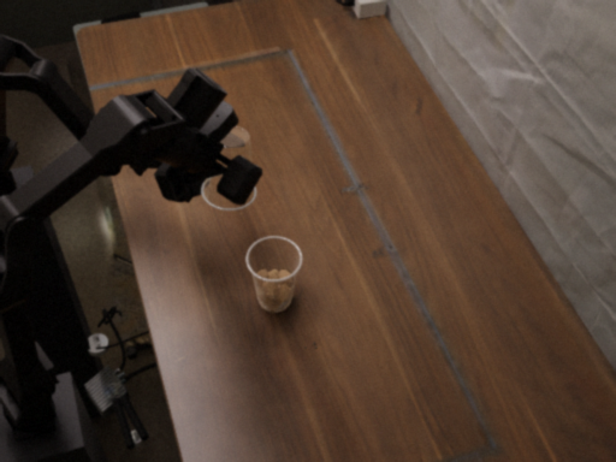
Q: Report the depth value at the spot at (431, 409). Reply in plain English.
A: 1.33 m.
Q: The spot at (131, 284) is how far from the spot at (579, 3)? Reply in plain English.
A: roughly 1.69 m
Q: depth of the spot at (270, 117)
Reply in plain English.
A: I'd say 1.75 m.
